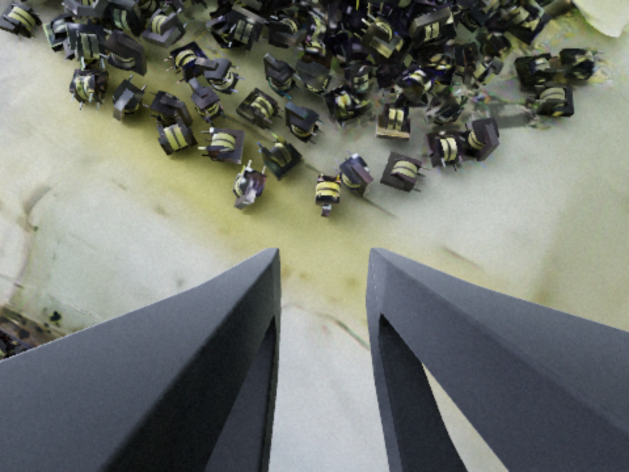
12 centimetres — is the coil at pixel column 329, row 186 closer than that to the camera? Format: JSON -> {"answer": false}
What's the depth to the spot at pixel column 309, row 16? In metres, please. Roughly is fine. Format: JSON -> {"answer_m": 0.18}
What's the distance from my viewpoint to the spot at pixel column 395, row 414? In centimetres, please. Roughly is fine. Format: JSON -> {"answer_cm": 6}
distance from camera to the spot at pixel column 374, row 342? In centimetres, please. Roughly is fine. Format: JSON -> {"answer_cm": 7}
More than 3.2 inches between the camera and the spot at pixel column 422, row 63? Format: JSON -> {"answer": true}
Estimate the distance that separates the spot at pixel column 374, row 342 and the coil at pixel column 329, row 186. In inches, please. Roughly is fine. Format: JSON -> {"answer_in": 4}
